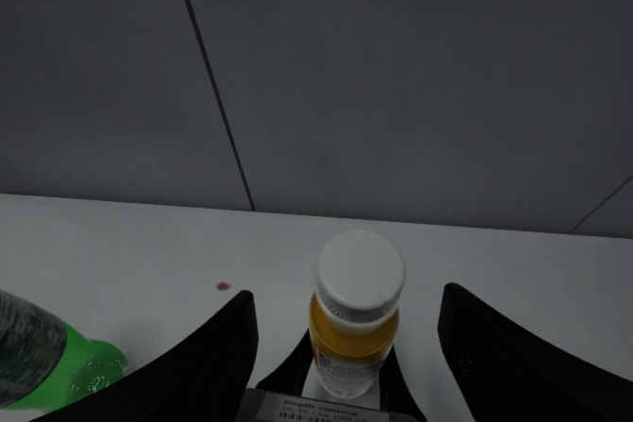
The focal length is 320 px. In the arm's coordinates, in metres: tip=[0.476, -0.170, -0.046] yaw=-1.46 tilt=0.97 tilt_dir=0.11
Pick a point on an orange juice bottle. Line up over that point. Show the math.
Orange juice bottle: pixel (335, 350)
Going straight down, the gripper lands at: (344, 347)
Gap right in the picture ~ -0.004 m
Gap up in the picture ~ -0.001 m
Picture right, in the arm's axes = (cos(yaw), sin(yaw)) = (cos(-1.46), sin(-1.46)) = (0.111, -0.994)
Picture up, in the arm's axes = (-sin(yaw), cos(yaw)) = (0.994, 0.111)
Move = gap right * picture right + gap up * picture up = -0.004 * (0.111, -0.994) + (-0.001) * (0.994, 0.111) = (-0.001, 0.004) m
Target = tip + move = (0.476, -0.170) + (-0.001, 0.004) = (0.475, -0.166) m
Length of the move = sqrt((-0.001)**2 + 0.004**2) = 0.004 m
Lined up already (within 0.02 m)? 0.004 < 0.02, so yes
